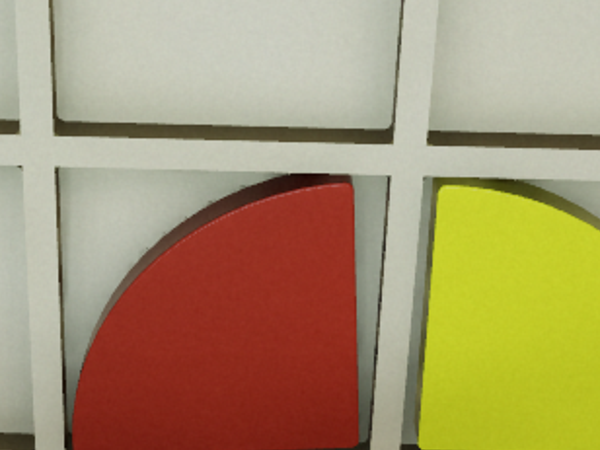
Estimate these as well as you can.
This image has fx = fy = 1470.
Measure pixel 314,295 to the yellow quarter round tile at 540,271, straight line. (in centimeters)

Approx. 2 cm.

i need the depth for the red quarter round tile at 217,318
(in centimeters)

Approx. 12 cm.

dist pixel 240,322 to pixel 400,106? (in centimeters)

Approx. 2 cm.

What depth does the camera see the yellow quarter round tile at 540,271 at? (in centimeters)

Approx. 12 cm.

